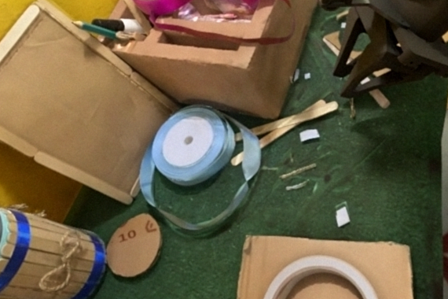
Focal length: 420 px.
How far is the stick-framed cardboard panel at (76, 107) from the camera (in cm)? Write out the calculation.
Actual size ≈ 13.1 cm
Endpoints: (33, 160), (119, 56)
Size in pixels = √((119 − 33)² + (160 − 56)²) = 135 px
Depth = focal length × actual size / size in pixels = 420 × 13.1 / 135 = 40.8 cm
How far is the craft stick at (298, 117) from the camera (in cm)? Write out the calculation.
Actual size ≈ 9.8 cm
Endpoints: (253, 133), (337, 105)
Size in pixels = √((337 − 253)² + (133 − 105)²) = 89 px
Depth = focal length × actual size / size in pixels = 420 × 9.8 / 89 = 46.2 cm
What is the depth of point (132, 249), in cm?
42.0
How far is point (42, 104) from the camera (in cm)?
39.8
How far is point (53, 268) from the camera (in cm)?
36.8
